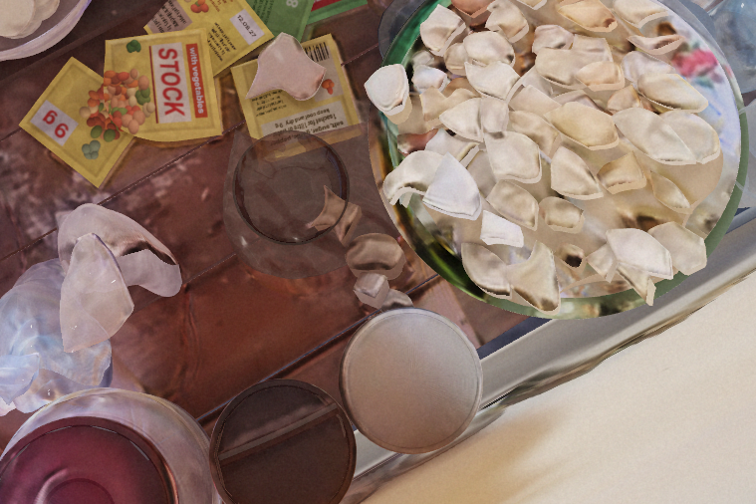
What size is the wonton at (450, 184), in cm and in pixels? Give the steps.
Actual size ≈ 3.2 cm
Opposite edges: (433, 177), (481, 199)
Apparent size = √((481 - 433)² + (199 - 177)²) = 53 px
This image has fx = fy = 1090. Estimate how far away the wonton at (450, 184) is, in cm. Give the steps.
Depth = focal length × actual size / apparent size = 1090 × 3.2 / 53 = 65.8 cm
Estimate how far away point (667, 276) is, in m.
0.660
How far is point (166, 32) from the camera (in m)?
0.851
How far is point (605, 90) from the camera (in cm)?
70.9
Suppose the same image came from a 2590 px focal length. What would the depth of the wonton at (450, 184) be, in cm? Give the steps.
Depth = focal length × actual size / apparent size = 2590 × 3.2 / 53 = 156.4 cm
